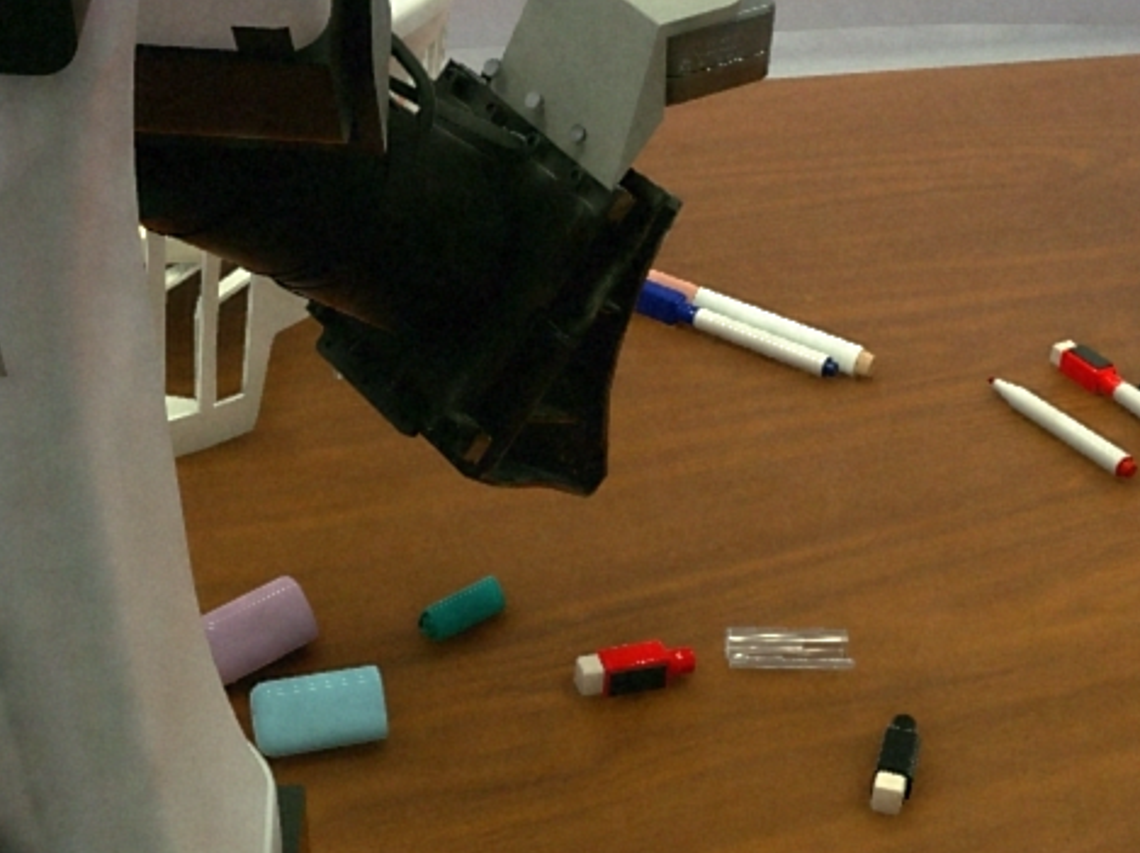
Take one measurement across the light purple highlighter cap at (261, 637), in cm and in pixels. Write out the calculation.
Actual size ≈ 2.4 cm
Edge pixels: (240, 595), (273, 660)
Size in pixels = √((273 − 240)² + (660 − 595)²) = 73 px
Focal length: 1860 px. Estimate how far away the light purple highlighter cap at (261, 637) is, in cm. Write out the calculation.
Distance from the camera = focal length × actual size / size in pixels = 1860 × 2.4 / 73 = 61.2 cm
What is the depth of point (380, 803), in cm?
57.6
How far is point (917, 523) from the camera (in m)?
0.740
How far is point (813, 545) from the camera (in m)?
0.719
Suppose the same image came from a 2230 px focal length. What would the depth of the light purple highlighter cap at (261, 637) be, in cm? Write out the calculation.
Distance from the camera = focal length × actual size / size in pixels = 2230 × 2.4 / 73 = 73.3 cm
